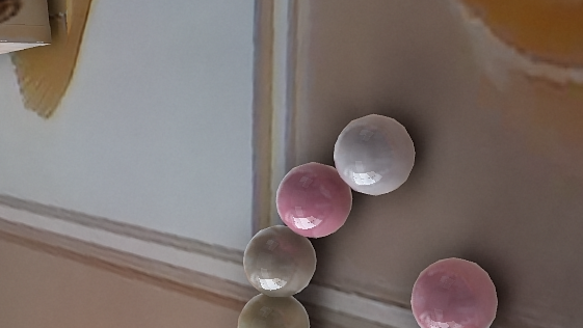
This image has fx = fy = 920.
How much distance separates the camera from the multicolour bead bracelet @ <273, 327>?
115 mm
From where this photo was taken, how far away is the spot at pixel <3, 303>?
183 mm
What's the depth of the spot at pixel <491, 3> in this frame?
100 mm
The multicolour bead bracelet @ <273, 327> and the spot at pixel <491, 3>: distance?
47 mm
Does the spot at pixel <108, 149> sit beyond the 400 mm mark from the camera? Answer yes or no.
No
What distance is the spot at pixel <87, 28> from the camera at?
156 mm
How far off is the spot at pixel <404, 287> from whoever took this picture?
110 mm
